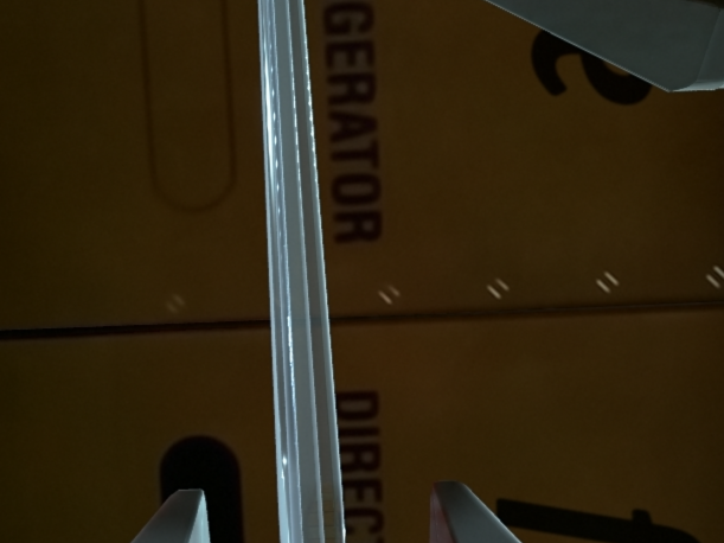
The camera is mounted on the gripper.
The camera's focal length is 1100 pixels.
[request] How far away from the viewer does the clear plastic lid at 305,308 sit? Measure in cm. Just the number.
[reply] 13.0
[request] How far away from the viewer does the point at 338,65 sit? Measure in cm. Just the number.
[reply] 76.0
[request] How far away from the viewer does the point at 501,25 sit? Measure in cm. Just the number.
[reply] 76.4
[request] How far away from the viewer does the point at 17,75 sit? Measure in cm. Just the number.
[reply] 74.7
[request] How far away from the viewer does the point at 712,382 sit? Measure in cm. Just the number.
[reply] 78.6
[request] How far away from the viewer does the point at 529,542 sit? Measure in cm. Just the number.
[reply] 79.1
